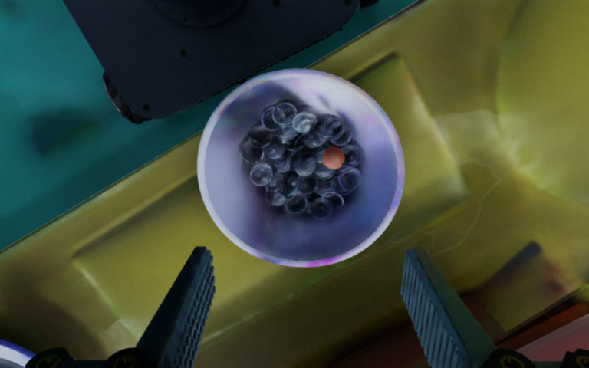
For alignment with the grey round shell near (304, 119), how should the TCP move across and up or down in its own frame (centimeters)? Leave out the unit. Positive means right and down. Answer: [0.1, -4.2]
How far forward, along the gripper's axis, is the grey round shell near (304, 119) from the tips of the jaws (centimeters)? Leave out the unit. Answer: 10.2
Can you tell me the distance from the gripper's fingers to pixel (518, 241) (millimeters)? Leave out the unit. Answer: 205
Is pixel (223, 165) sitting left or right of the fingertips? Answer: left
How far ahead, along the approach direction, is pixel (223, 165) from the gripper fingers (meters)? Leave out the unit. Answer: 0.084
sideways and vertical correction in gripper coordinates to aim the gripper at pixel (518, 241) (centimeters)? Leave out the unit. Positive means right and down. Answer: [16.5, 5.5]
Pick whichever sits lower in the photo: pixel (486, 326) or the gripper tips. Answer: pixel (486, 326)
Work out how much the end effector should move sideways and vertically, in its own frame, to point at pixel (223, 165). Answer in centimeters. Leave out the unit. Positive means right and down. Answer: [-5.2, -1.6]
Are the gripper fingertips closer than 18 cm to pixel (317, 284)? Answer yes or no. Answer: yes
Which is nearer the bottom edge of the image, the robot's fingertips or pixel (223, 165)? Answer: the robot's fingertips
